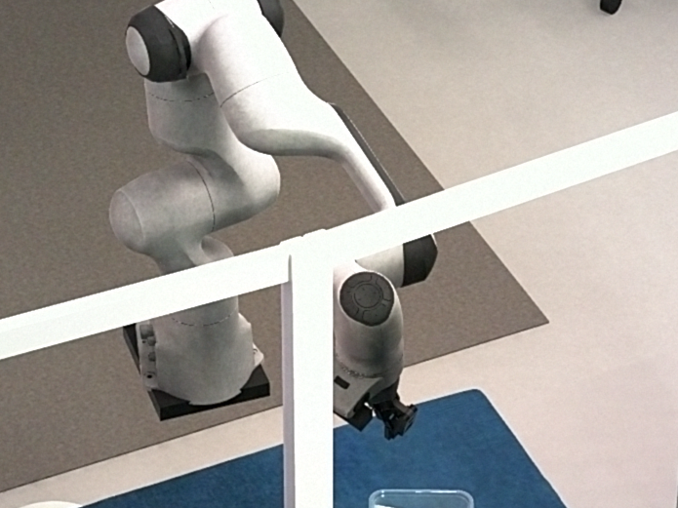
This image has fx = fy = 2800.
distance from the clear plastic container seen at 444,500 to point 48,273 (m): 1.77
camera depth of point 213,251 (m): 4.02
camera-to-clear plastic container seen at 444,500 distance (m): 3.93
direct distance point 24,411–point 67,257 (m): 0.46
